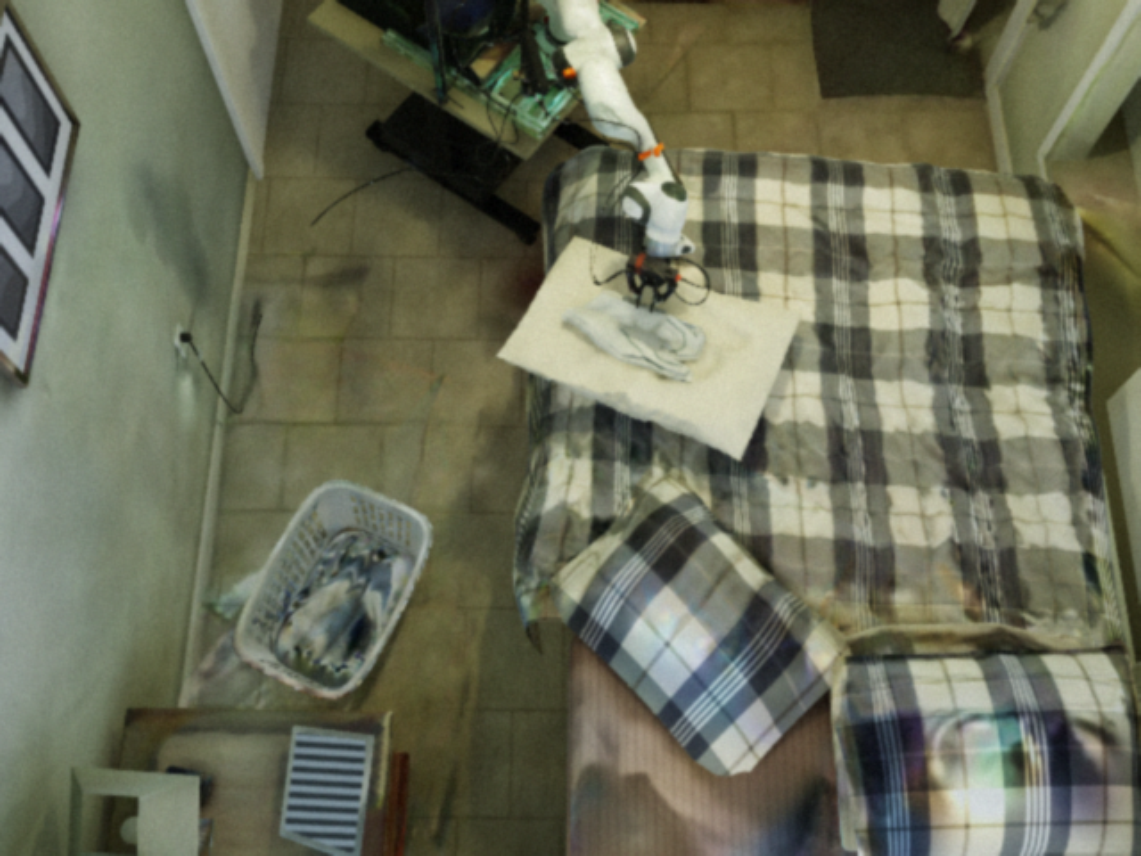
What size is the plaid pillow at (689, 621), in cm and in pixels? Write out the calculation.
Actual size ~ 65.2 cm
Edge pixels: (600, 536), (794, 721)
Size in pixels = sqrt((794 - 600)**2 + (721 - 536)**2) = 268 px
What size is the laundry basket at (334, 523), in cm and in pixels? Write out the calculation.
Actual size ~ 60.7 cm
Edge pixels: (284, 684), (380, 494)
Size in pixels = sqrt((380 - 284)**2 + (684 - 494)**2) = 213 px
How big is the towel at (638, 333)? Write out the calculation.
Actual size ~ 35.4 cm
Edge pixels: (573, 308), (698, 357)
Size in pixels = sqrt((698 - 573)**2 + (357 - 308)**2) = 134 px
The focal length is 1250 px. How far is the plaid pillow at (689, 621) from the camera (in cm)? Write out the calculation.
Depth = focal length * actual size / size in pixels = 1250 * 65.2 / 268 = 304.1 cm
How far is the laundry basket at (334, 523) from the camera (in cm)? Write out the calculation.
Depth = focal length * actual size / size in pixels = 1250 * 60.7 / 213 = 356.2 cm
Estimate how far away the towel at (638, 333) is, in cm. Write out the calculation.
Depth = focal length * actual size / size in pixels = 1250 * 35.4 / 134 = 330.2 cm
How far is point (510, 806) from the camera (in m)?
3.575
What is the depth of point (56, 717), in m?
2.733
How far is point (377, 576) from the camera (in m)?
3.697
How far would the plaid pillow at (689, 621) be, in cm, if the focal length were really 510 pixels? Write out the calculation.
Depth = focal length * actual size / size in pixels = 510 * 65.2 / 268 = 124.1 cm
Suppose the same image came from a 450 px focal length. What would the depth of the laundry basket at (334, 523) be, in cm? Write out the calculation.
Depth = focal length * actual size / size in pixels = 450 * 60.7 / 213 = 128.2 cm
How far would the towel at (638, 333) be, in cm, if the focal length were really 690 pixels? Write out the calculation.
Depth = focal length * actual size / size in pixels = 690 * 35.4 / 134 = 182.3 cm
